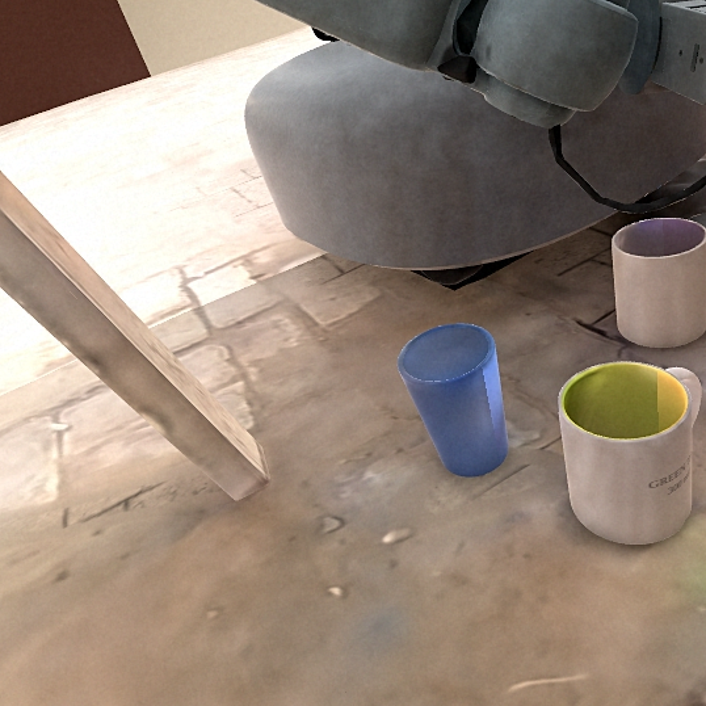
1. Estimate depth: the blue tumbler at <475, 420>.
About 48.0 cm
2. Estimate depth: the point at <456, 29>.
About 39.4 cm
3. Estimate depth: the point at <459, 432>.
About 48.6 cm
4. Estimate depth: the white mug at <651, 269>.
About 53.9 cm
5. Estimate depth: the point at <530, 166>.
About 59.8 cm
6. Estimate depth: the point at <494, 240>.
About 63.8 cm
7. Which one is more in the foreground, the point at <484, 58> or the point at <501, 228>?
The point at <484, 58>
